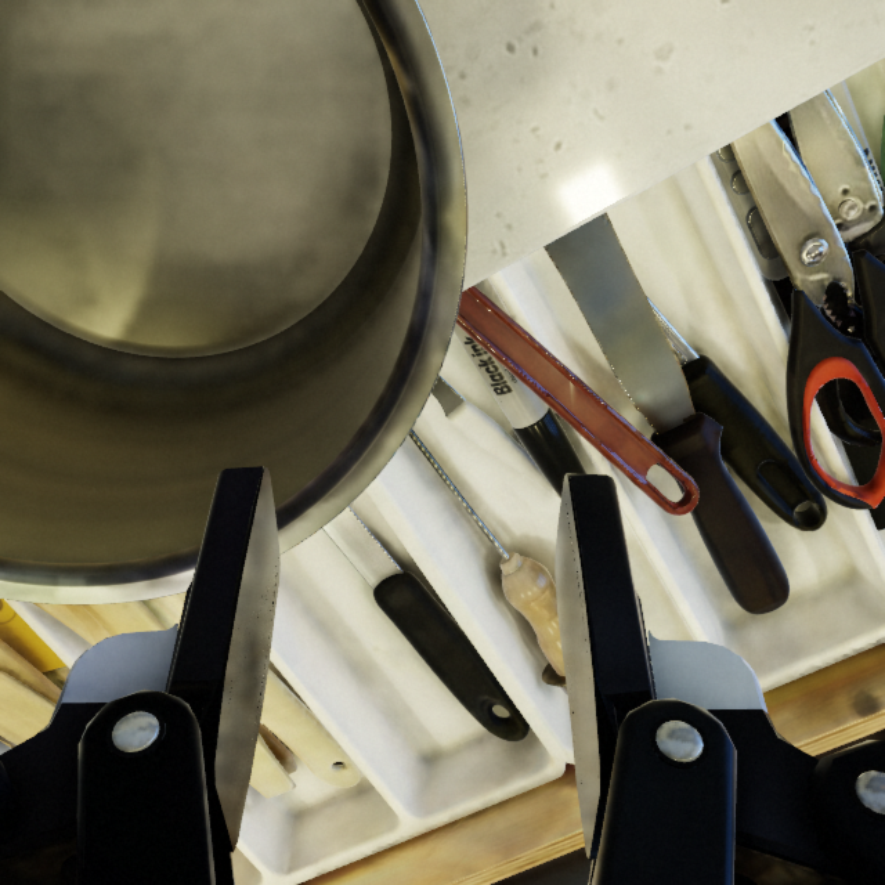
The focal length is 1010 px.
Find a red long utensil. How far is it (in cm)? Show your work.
Position in the image: (575, 405)
Edges: (561, 418), (589, 387)
Size in pixels = sqrt((589 - 561)^2 + (418 - 387)^2) = 42 px
Real size ≈ 1.8 cm
Distance = focal length * real size / size in pixels = 1010 * 1.8 / 42 = 43.3 cm
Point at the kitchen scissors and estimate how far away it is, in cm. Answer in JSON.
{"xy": [794, 190], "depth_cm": 39.3}
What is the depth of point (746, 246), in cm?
40.9
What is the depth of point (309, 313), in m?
0.299
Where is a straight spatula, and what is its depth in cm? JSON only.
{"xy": [646, 353], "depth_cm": 43.9}
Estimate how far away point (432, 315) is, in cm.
19.4
